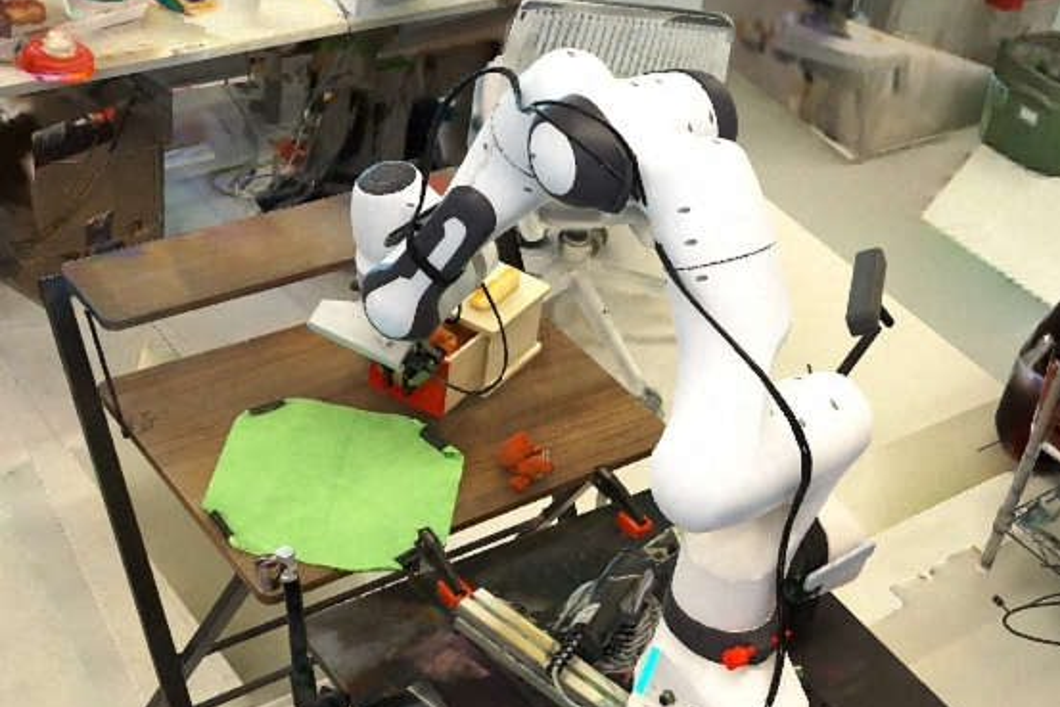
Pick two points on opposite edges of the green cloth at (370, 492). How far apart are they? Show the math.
Real size: about 29.7 cm
Edge pixels: (218, 463), (453, 509)
Apparent size = sqrt((453 - 218)^2 + (509 - 463)^2) = 239 px
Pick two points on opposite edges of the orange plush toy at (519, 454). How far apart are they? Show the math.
Real size: about 6.3 cm
Edge pixels: (509, 437), (534, 478)
Apparent size = sqrt((534 - 509)^2 + (478 - 437)^2) = 48 px
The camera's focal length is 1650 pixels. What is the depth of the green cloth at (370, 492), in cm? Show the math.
Depth = focal length * real size / apparent size = 1650 * 29.7 / 239 = 205.0 cm
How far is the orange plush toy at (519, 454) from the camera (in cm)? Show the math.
Depth = focal length * real size / apparent size = 1650 * 6.3 / 48 = 216.6 cm
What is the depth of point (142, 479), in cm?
302.5
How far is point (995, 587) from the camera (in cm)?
318.1
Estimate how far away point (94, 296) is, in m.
2.067
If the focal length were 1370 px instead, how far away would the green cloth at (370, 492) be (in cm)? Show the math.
Depth = focal length * real size / apparent size = 1370 * 29.7 / 239 = 170.2 cm
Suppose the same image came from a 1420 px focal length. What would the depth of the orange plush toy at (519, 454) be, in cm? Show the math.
Depth = focal length * real size / apparent size = 1420 * 6.3 / 48 = 186.4 cm
